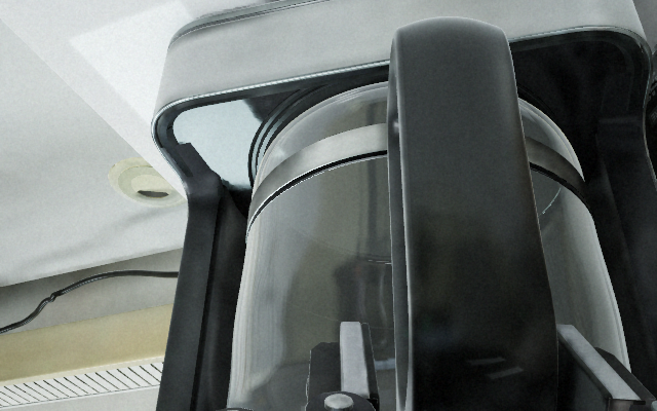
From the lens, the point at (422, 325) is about 5.2 inches away.
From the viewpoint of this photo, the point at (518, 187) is 5.9 inches away.
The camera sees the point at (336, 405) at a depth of 4.5 inches.
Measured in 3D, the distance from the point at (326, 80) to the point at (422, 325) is 5.5 inches.
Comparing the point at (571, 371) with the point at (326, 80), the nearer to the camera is the point at (571, 371).
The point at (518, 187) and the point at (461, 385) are 1.9 inches apart.
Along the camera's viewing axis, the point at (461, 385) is 5.1 inches out.
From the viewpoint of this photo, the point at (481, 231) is 5.6 inches away.
